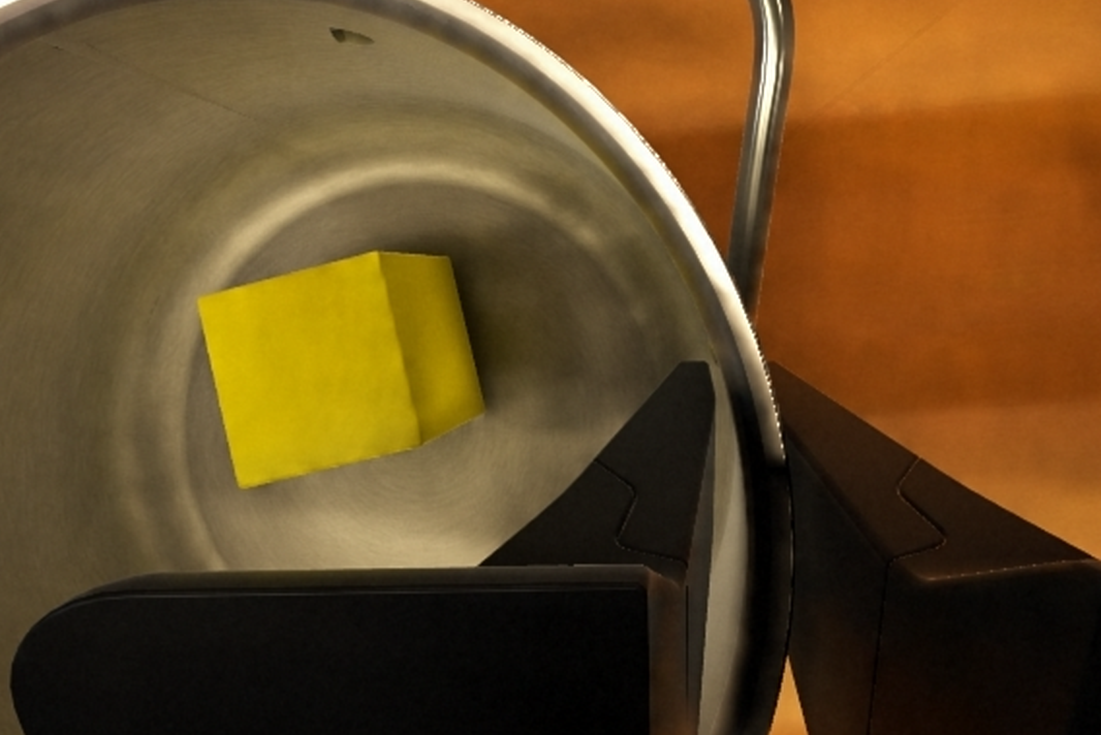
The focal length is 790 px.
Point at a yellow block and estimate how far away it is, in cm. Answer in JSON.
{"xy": [409, 367], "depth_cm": 11.5}
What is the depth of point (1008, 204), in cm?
15.5
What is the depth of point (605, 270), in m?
0.14
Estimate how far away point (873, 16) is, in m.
0.16
